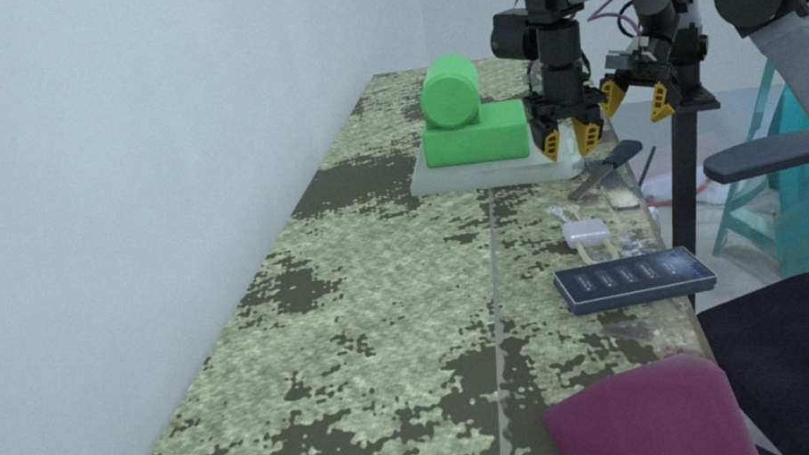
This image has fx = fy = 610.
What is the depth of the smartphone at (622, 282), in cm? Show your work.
Real size ≈ 17.6 cm
Endpoints: (561, 294), (706, 266)
Apparent size = sqrt((706 - 561)^2 + (294 - 266)^2) = 148 px
Depth = focal length * real size / apparent size = 610 * 17.6 / 148 = 72.5 cm
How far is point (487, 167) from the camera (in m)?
1.100
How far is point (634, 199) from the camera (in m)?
0.941
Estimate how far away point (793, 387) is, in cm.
106.4
